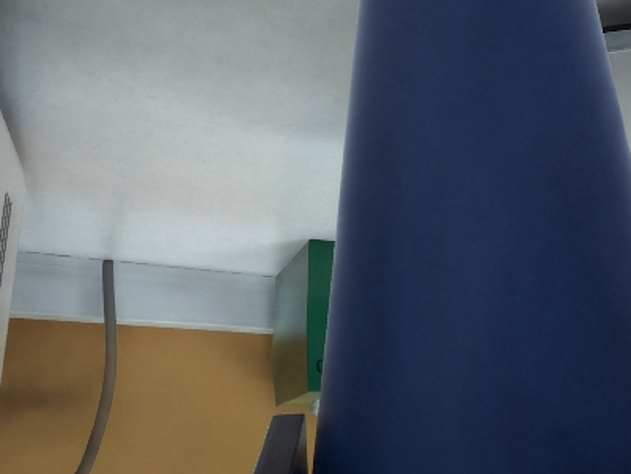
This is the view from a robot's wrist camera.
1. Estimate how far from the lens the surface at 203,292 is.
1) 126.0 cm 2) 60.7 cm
2
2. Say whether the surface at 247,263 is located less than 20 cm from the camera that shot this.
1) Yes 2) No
2
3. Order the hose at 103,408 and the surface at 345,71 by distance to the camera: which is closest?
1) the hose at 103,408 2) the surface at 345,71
2
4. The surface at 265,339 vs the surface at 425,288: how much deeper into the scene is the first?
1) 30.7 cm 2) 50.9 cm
2
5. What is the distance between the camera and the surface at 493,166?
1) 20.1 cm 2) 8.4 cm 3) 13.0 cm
3
